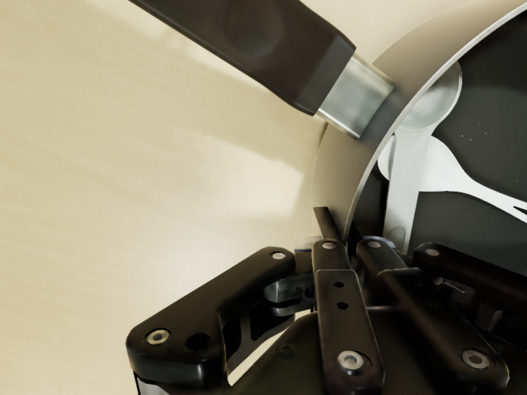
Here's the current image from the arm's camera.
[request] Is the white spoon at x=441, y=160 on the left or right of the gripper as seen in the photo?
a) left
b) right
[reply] b
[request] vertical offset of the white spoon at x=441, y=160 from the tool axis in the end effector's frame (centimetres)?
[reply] 1.7 centimeters up.
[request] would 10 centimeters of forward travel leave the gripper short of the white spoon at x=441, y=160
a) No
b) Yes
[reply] a
